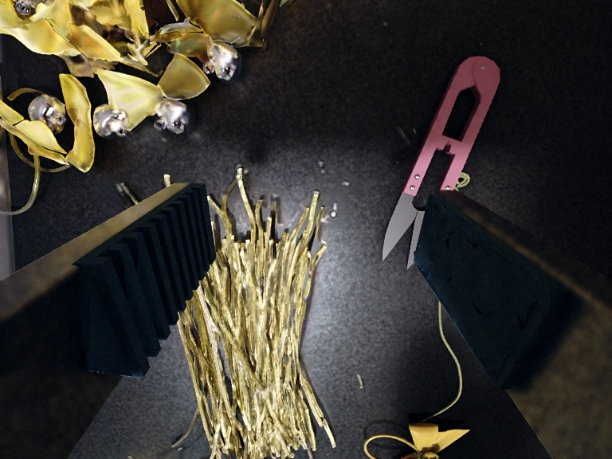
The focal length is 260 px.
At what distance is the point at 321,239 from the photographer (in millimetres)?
146

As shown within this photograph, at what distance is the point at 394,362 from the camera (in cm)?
16.1

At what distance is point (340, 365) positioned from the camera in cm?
16.1

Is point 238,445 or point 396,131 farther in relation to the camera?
point 238,445

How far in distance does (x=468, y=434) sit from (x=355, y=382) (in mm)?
85

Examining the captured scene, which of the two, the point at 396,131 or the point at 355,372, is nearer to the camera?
the point at 396,131

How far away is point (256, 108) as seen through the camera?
0.434 ft

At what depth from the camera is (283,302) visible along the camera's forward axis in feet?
0.493

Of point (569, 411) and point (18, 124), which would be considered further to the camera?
point (18, 124)

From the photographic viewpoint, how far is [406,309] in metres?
0.154

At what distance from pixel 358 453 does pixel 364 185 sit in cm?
17.6

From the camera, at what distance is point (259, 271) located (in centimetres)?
14.6

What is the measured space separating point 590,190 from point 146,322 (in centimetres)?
20.7

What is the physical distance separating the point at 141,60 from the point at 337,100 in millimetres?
97

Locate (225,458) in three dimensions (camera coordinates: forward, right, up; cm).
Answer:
(17.5, -5.4, -15.3)

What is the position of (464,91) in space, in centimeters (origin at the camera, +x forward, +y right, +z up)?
(13.1, 7.9, 6.9)

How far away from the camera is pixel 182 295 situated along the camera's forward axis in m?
0.061
